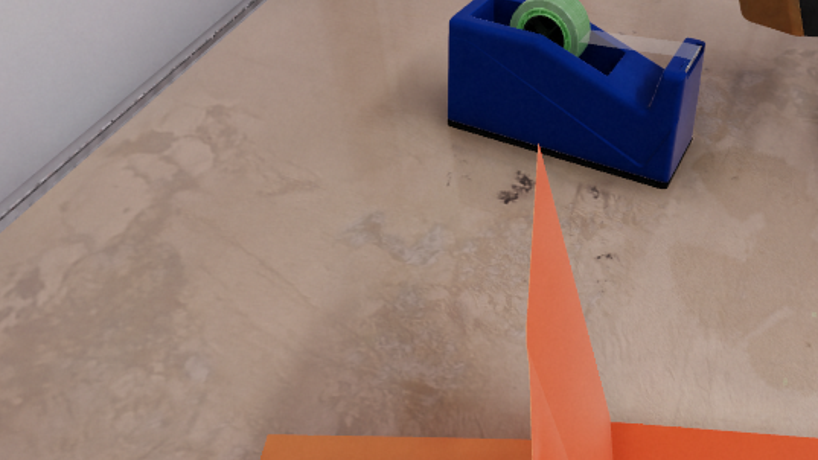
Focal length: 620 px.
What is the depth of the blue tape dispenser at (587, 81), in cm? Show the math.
Physical size ≈ 15.2 cm
Endpoints: (448, 40), (695, 114)
Apparent size = sqrt((695 - 448)^2 + (114 - 40)^2) = 258 px
Distance = focal length * physical size / apparent size = 620 * 15.2 / 258 = 36.5 cm
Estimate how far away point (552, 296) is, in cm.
15.6
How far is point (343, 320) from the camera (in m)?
0.301
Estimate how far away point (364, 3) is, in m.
0.535
